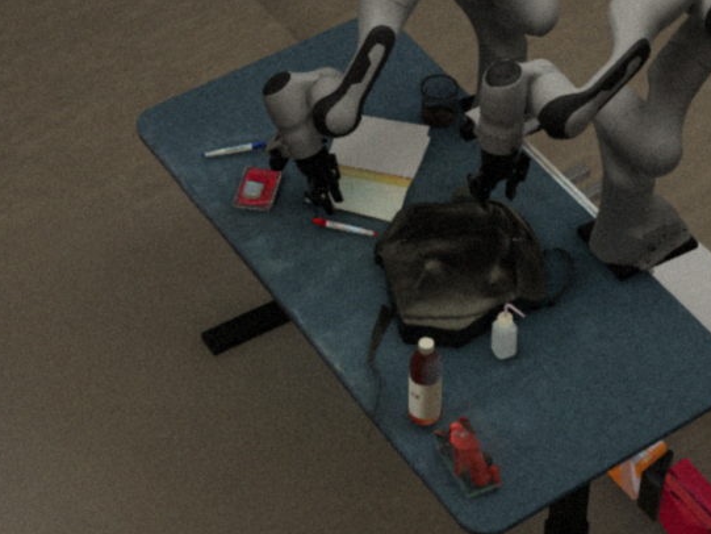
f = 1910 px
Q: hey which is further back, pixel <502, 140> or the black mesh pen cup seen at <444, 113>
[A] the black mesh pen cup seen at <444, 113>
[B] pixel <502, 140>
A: [A]
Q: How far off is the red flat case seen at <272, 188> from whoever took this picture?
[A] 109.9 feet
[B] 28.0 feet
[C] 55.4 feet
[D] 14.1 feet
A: [D]
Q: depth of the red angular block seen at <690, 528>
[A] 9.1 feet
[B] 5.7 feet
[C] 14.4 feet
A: [C]
